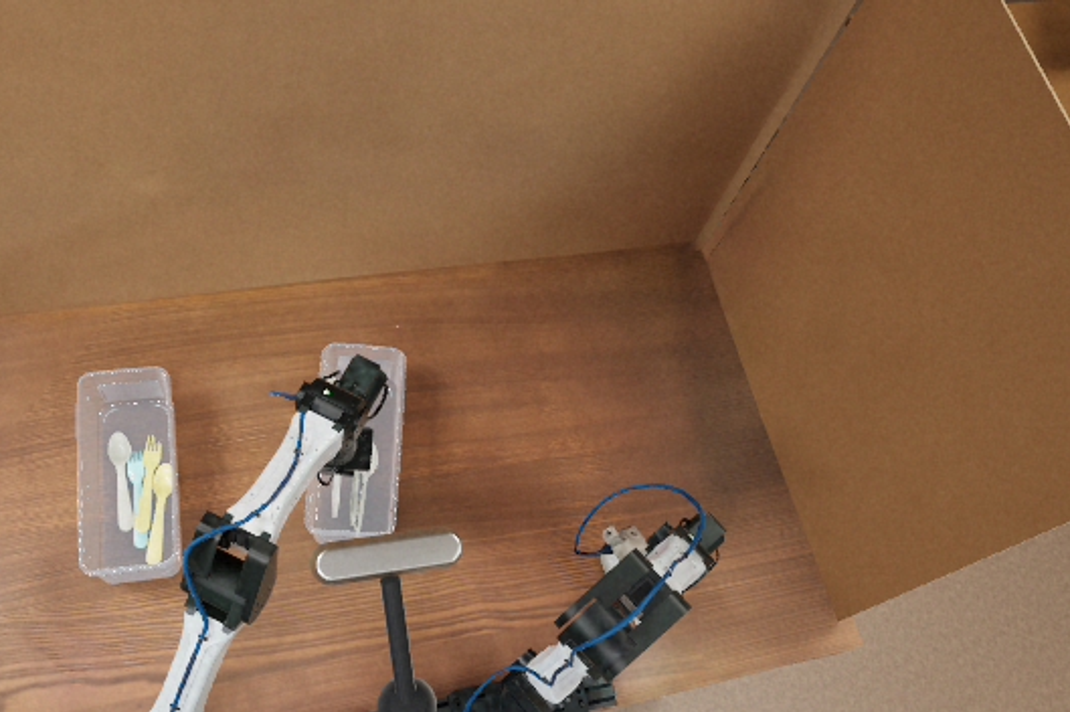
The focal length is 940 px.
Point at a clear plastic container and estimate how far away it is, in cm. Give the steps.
Position in the image: (114, 411)
Edges: (122, 368), (131, 582)
Apparent size = sqrt((131 - 122)**2 + (582 - 368)**2) = 214 px
Actual size ~ 32.4 cm
Depth = focal length * actual size / apparent size = 940 * 32.4 / 214 = 142.3 cm
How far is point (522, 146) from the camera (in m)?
1.43
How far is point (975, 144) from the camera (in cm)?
109.7
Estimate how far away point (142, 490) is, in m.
1.44
